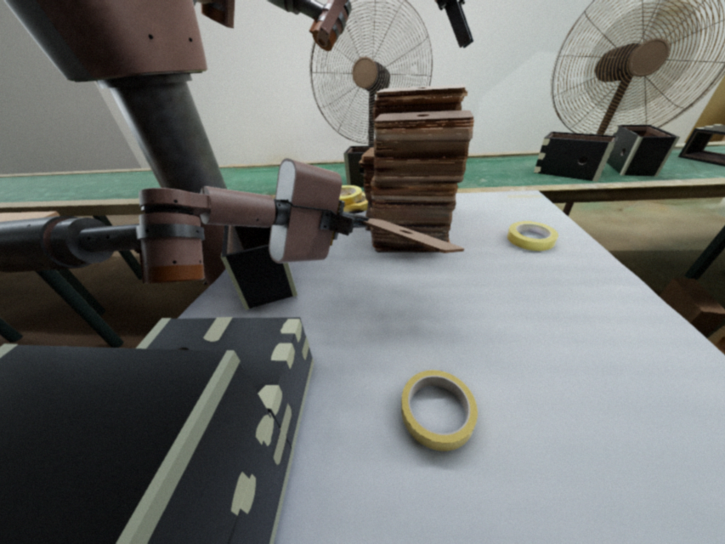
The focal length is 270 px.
How much deeper does the standing floor fan at (377, 43) sit in the image than the yellow tape roll at (421, 433) (cm)?
104.1
Which one is more distant from the lens: the brown panel at (421, 237) or the taped black box at (252, 528)?
brown panel
Farther one, the surface at (393, 131) or the surface at (288, 254)?
surface at (393, 131)
Can you tell me which is farther away, the surface at (3, 484) or the surface at (444, 189)?
surface at (444, 189)
